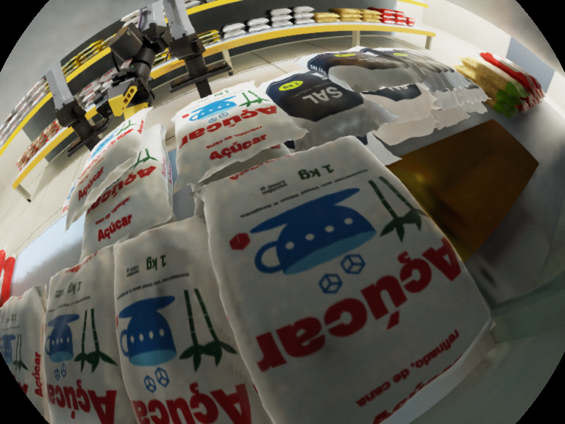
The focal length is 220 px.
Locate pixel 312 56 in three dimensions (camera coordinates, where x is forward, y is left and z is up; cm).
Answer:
(28.8, -4.8, 25.3)

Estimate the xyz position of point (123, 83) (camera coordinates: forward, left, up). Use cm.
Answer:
(27.2, 28.9, 23.4)

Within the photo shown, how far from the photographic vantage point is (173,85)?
54.2 cm

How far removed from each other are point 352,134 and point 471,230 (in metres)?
0.192

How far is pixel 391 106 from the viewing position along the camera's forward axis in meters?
0.243

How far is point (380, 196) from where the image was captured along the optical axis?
0.142 meters

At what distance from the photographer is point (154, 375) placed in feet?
0.292

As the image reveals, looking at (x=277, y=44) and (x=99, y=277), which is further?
(x=277, y=44)

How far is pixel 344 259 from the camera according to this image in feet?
0.388

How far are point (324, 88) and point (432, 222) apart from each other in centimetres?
22.1

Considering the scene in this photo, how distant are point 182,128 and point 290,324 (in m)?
0.262

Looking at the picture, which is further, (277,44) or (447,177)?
(277,44)

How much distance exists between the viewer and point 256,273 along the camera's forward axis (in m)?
0.120

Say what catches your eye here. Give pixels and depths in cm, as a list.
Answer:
- white sugar bag (116, 157): 19.0 cm

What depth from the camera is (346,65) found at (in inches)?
9.17

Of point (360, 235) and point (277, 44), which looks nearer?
point (360, 235)

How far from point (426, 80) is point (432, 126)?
0.080 metres

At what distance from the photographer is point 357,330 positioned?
97 mm
